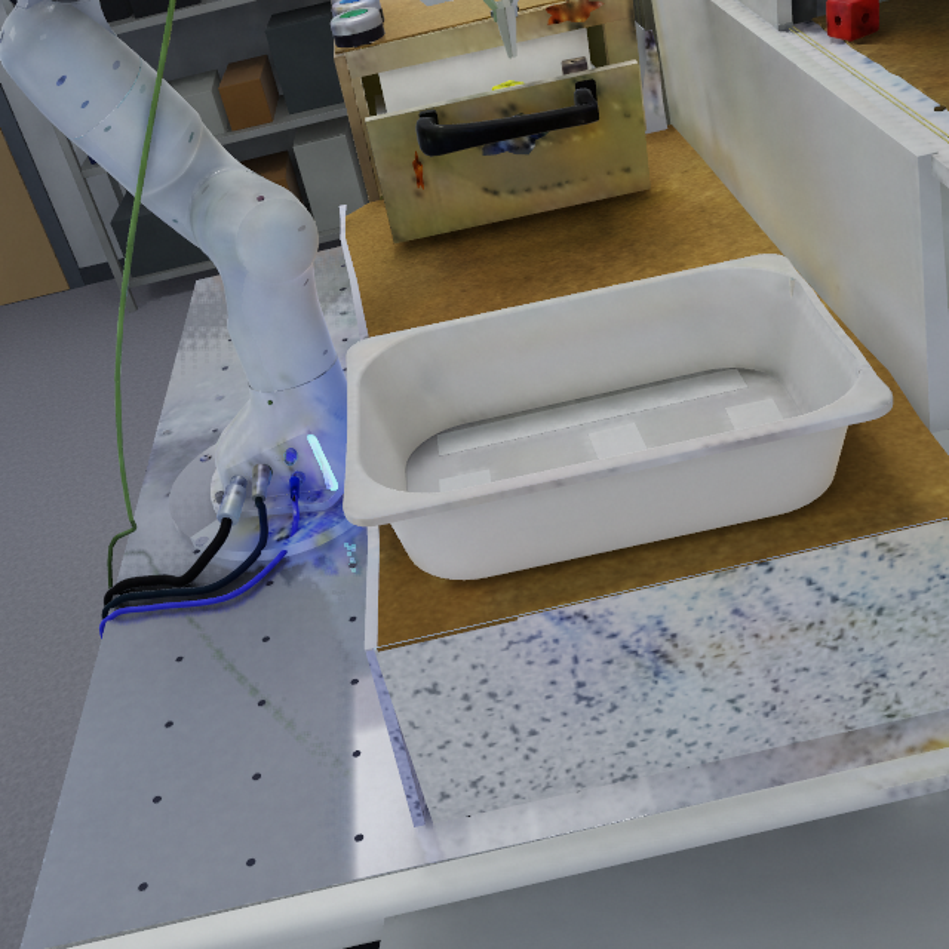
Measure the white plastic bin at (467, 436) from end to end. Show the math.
Real size ≈ 41.4 cm
Edge pixels: (345, 475), (867, 363)
Size in the image = √((867 - 345)² + (475 - 363)²) = 534 px
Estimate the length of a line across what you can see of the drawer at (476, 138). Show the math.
Real size ≈ 34.1 cm
Edge pixels: (375, 160), (641, 103)
Size in the image = √((641 - 375)² + (160 - 103)²) = 272 px
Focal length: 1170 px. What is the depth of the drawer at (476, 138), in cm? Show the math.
Distance = focal length × real size / size in the image = 1170 × 34.1 / 272 = 146.7 cm
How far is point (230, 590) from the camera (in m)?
1.329
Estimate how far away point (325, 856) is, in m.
0.986
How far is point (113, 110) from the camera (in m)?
1.124
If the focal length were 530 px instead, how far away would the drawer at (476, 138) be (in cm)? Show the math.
Distance = focal length × real size / size in the image = 530 × 34.1 / 272 = 66.4 cm
